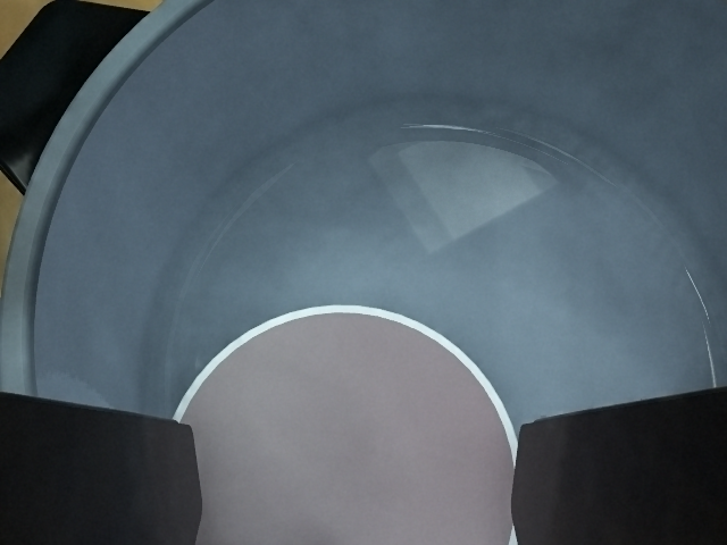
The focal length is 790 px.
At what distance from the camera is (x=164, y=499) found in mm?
67

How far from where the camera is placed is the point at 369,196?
170 mm

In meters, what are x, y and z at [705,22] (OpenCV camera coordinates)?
(0.054, -0.039, 0.124)

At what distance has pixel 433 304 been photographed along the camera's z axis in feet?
0.533

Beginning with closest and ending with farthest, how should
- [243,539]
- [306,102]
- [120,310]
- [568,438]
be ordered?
[568,438], [243,539], [120,310], [306,102]

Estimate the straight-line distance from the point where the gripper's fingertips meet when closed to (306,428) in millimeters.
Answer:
31

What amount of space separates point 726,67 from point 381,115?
7.1cm

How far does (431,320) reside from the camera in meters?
0.161

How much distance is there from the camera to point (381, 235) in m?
0.167

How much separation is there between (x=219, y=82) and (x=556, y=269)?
0.078m

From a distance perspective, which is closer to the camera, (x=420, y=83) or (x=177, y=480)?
(x=177, y=480)

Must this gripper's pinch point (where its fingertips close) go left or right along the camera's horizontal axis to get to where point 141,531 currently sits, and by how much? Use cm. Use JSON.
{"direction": "left", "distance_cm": 1.6}

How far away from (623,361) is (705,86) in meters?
0.055

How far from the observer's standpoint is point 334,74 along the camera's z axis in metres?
0.155

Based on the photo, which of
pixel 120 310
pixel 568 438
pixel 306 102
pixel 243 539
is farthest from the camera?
pixel 306 102

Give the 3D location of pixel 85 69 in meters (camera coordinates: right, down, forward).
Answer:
(-0.042, -0.031, 0.120)

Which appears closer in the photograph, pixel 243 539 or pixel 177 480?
pixel 177 480

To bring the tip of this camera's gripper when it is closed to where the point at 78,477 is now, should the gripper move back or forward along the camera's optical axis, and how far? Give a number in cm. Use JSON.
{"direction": "back", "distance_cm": 3.2}

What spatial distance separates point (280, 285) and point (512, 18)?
0.069 metres

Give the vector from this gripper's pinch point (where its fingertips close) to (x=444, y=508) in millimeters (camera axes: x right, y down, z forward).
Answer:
(12, 12, 26)

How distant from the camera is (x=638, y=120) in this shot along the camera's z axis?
15.3 cm

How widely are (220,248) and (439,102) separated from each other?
0.056 meters

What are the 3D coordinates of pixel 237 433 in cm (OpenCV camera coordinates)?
(-1.7, 2.2, 11.1)

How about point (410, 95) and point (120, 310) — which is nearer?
point (120, 310)

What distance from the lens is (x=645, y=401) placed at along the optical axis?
0.158 ft

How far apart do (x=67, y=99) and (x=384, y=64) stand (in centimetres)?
6.4

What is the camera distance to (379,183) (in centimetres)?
17.1
